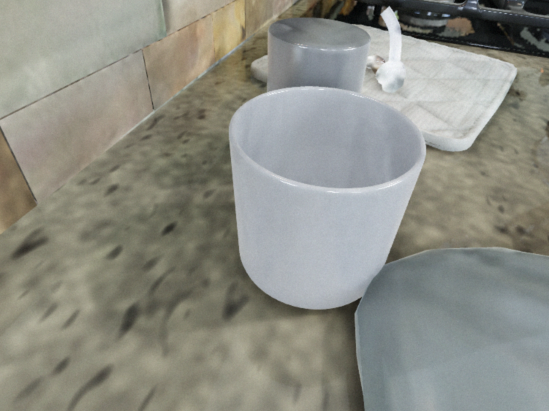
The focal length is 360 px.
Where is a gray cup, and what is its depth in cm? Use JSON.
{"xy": [323, 239], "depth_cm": 11.5}
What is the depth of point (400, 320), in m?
0.121
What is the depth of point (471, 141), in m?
0.246
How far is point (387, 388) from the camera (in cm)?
10.6
